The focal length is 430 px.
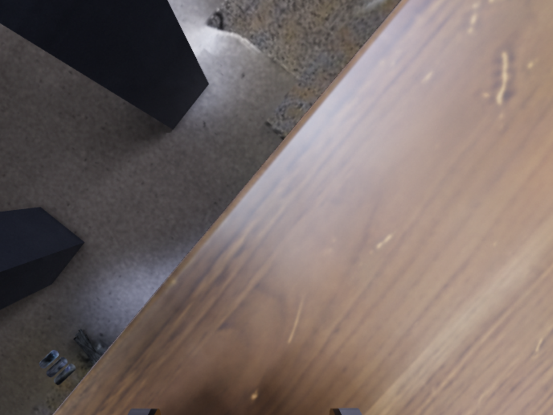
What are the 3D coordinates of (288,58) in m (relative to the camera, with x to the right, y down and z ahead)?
(0.026, -0.355, 1.042)

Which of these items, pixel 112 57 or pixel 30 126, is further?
pixel 30 126

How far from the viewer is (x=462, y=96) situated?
0.19m

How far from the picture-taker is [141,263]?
1055mm

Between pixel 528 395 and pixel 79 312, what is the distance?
1074 millimetres

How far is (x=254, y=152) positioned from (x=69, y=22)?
2.155 ft

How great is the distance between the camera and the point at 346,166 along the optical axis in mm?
188

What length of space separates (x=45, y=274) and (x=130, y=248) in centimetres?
20.3

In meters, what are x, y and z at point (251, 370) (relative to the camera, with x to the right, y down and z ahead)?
(-0.011, 0.075, 0.192)

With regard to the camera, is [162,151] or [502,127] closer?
[502,127]

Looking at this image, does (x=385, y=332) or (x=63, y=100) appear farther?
(x=63, y=100)

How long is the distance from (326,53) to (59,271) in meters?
0.84

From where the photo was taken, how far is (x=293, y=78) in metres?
1.05

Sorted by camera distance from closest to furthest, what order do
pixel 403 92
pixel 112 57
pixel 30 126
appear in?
pixel 403 92 < pixel 112 57 < pixel 30 126

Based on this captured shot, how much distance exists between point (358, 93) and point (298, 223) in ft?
0.20

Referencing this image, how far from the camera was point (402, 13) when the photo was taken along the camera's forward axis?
0.609 ft

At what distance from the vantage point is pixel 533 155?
0.629 ft

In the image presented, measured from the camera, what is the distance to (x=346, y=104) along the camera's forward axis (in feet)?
0.61

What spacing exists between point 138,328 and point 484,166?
0.553ft

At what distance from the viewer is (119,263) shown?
3.452ft

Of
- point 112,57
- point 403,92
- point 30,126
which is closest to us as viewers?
point 403,92

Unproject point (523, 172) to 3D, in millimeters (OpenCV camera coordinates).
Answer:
(106, -15, 192)

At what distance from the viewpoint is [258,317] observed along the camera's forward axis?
190 mm
